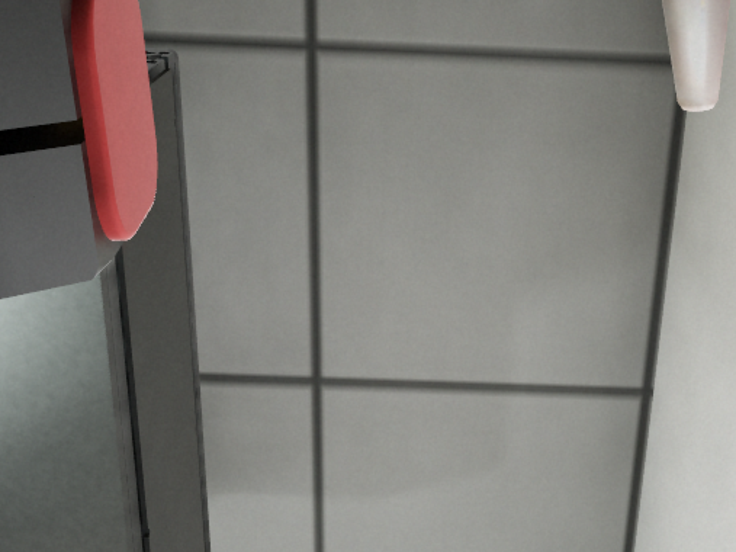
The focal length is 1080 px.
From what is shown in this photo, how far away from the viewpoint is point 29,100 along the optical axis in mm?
131

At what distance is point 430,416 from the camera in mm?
1031

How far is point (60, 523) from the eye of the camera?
0.623m

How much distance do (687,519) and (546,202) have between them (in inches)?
11.63

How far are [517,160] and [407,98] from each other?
0.358ft

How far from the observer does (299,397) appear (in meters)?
1.035

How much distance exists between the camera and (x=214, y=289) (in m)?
1.001

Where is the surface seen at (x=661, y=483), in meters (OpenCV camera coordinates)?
(0.265, 0.187, 0.951)

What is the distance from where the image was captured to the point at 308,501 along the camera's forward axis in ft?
3.537

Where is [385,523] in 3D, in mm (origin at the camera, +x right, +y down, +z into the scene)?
(18, 248, 1081)

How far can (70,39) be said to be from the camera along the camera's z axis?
5.22 inches

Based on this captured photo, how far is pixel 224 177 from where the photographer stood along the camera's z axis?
96.0cm

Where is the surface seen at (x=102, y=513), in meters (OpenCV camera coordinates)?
(-0.146, 0.132, 0.619)

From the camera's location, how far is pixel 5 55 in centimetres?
12.8
